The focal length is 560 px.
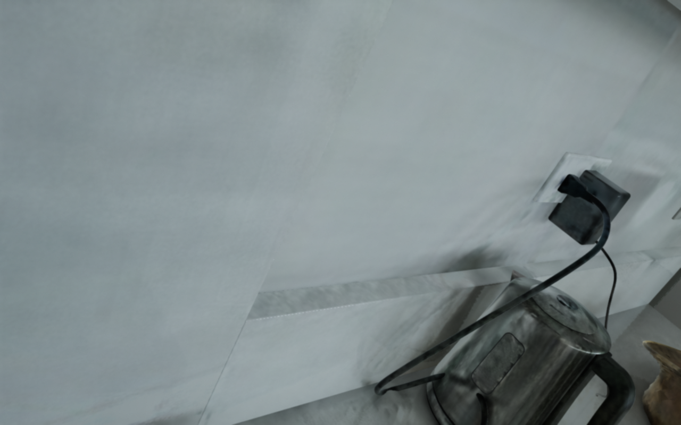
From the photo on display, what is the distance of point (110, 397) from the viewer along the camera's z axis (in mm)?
415

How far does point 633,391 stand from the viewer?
1.877 feet

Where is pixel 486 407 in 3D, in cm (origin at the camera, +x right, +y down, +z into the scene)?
(16.0, 21.5, 61.5)

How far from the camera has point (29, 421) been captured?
0.382m

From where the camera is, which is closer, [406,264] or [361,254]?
[361,254]

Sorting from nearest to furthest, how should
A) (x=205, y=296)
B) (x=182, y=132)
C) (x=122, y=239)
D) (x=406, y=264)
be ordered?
1. (x=182, y=132)
2. (x=122, y=239)
3. (x=205, y=296)
4. (x=406, y=264)

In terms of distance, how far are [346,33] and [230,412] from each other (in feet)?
1.221

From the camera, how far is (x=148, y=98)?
0.930 feet

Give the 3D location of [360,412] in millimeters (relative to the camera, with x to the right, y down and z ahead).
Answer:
(23, 226, 631)

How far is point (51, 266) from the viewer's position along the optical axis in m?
0.314

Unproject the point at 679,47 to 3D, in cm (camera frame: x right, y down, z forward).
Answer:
(38.9, -19.0, 64.2)

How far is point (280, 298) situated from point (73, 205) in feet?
0.748

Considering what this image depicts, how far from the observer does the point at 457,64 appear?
0.444 meters

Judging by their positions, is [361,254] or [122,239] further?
[361,254]

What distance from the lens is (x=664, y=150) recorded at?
2.690 ft

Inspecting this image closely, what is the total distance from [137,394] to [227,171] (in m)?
0.207

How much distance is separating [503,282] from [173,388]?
43.1cm

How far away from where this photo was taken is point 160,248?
35.1cm

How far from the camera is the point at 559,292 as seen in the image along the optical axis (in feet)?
2.154

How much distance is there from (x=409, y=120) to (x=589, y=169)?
35.7 cm

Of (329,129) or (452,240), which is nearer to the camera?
(329,129)

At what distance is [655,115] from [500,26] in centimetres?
39.4

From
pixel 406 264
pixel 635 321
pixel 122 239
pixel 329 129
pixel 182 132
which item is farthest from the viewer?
pixel 635 321
